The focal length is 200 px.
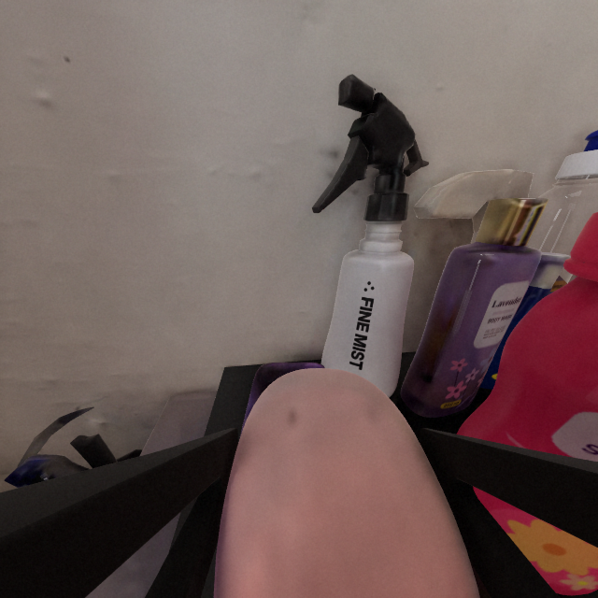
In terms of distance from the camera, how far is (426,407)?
0.18 m

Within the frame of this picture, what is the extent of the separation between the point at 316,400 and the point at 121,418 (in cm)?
31.6

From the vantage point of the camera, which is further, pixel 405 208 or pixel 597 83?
pixel 597 83

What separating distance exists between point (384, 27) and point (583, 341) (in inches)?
9.10

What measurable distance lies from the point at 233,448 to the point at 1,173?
0.26 m

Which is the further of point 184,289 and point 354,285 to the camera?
point 184,289

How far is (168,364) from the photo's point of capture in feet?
0.76

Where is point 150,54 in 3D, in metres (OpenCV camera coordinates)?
(-0.101, -0.166, 0.134)

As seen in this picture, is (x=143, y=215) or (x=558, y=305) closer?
(x=558, y=305)

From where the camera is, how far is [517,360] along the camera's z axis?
86 millimetres

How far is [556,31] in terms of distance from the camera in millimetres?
161

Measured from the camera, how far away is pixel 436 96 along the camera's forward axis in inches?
6.56

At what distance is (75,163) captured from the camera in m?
0.15

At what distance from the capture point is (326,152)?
171 millimetres

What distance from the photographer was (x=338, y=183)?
126 millimetres

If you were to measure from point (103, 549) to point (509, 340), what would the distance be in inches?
5.55

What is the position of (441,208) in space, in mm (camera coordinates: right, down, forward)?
(117, -74, 162)
